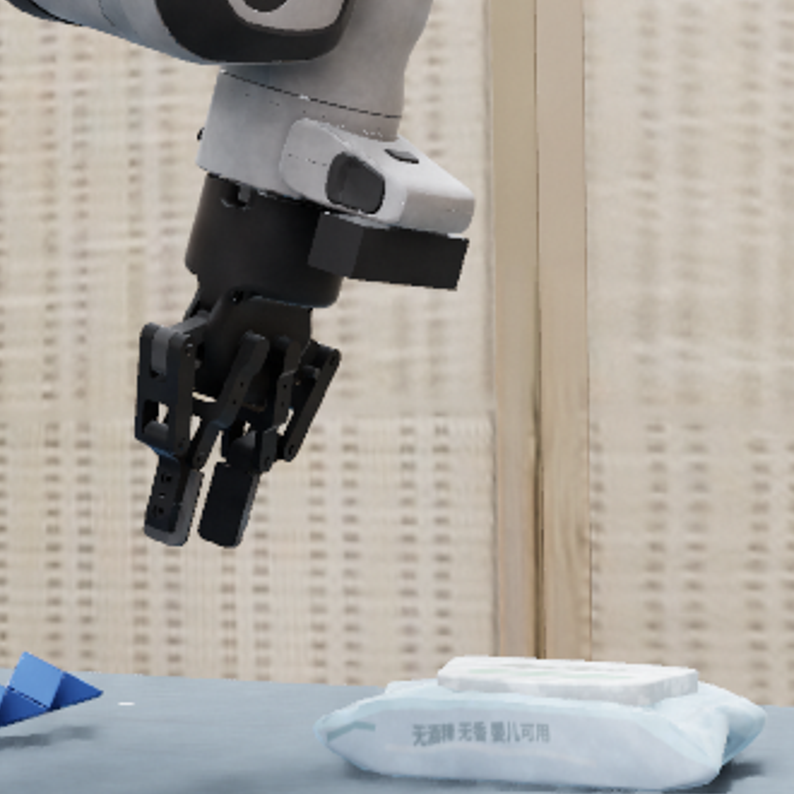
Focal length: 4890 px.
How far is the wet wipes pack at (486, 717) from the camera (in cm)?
230.5
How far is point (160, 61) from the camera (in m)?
3.071
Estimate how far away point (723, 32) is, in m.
2.901
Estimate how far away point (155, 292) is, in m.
3.086
